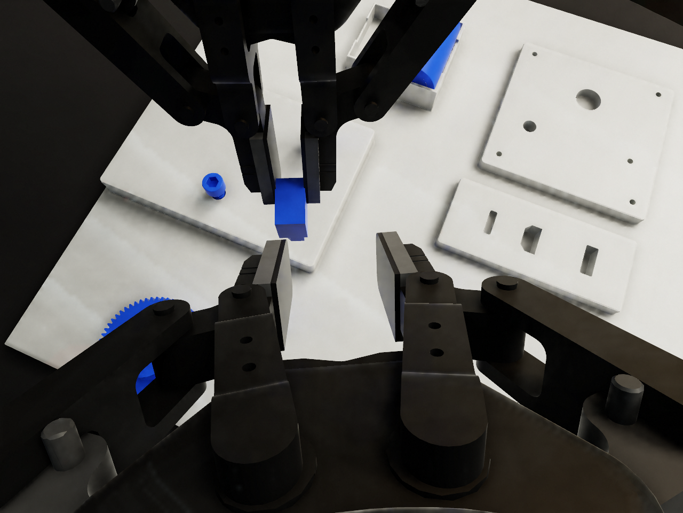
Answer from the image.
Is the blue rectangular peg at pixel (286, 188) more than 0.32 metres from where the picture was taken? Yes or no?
No
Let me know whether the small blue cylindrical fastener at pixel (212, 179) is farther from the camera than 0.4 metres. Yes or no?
No
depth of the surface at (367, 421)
0.076 metres
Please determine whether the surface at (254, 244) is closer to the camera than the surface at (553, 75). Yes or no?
Yes
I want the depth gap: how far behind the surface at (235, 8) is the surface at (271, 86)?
0.206 metres
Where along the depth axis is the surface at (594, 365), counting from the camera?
0.088 metres
